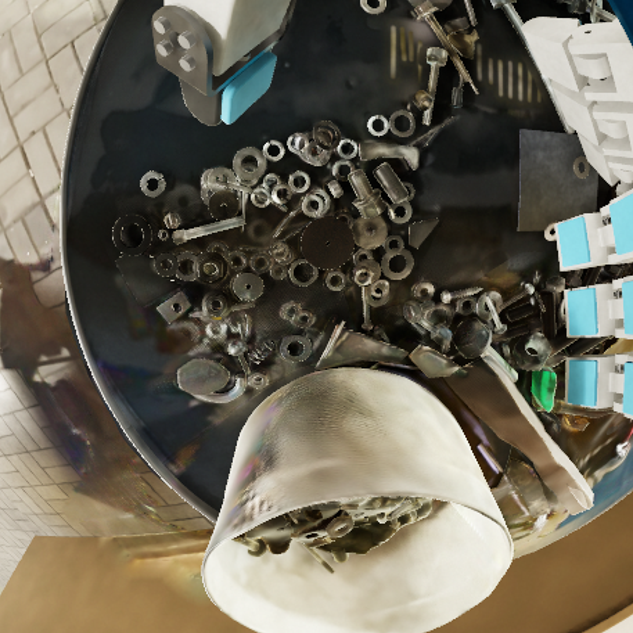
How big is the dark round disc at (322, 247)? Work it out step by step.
Physical span ~ 2.6 cm
Edges: (308, 261), (346, 224)
Span in the image = sqrt((346 - 308)**2 + (261 - 224)**2) = 53 px
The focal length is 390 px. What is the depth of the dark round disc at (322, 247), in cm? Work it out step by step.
Depth = focal length * physical span / span in the image = 390 * 2.6 / 53 = 19.1 cm
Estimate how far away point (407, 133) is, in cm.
17.5
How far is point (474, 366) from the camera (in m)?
0.190
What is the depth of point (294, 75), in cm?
16.6
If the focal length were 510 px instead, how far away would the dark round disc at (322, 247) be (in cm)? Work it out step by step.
Depth = focal length * physical span / span in the image = 510 * 2.6 / 53 = 25.0 cm
